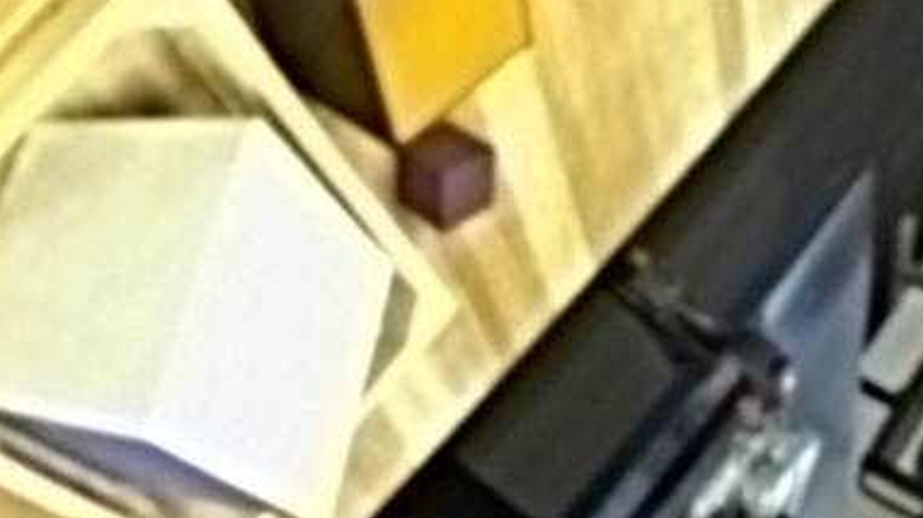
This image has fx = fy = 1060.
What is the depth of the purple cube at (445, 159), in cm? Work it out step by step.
True span: about 4.1 cm
Endpoints: (445, 118), (445, 234)
Apparent span = 234 - 118 = 116 px
Depth = focal length * true span / apparent span = 1060 * 4.1 / 116 = 37.5 cm
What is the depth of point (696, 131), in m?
0.521
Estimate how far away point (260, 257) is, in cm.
21.5
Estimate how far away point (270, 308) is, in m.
0.217
